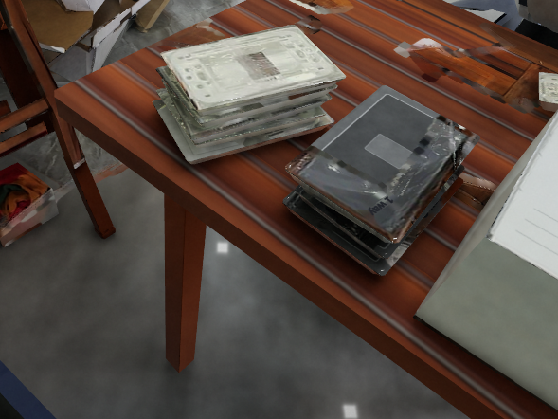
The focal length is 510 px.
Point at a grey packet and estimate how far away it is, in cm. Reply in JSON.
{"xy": [421, 148], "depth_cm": 36.9}
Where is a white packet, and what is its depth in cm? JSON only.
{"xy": [208, 73], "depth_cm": 38.4}
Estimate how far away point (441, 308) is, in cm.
31.2
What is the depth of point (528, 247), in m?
0.27
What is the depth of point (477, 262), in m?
0.28
